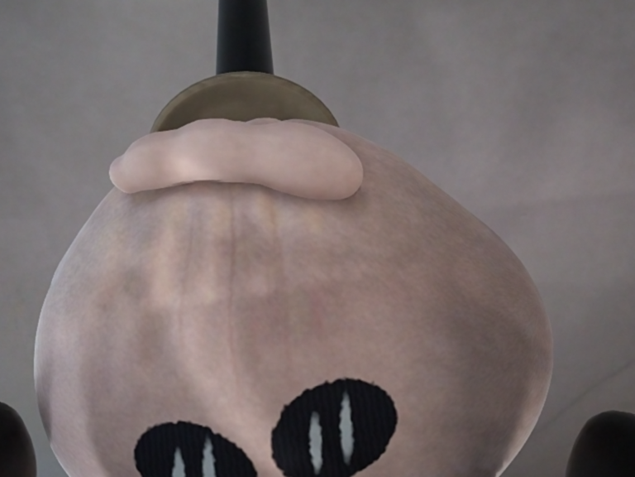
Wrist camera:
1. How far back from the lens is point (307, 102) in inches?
Roughly 5.9 inches.
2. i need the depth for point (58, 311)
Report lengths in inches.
Roughly 4.4 inches.
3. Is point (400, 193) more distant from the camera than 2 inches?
Yep.
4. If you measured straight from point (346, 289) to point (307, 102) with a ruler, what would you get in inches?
Roughly 2.5 inches.
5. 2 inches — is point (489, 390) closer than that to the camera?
Nope.
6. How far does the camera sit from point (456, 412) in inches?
Roughly 4.1 inches.
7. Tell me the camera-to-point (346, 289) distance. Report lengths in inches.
Roughly 3.9 inches.
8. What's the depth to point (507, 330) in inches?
Roughly 4.3 inches.
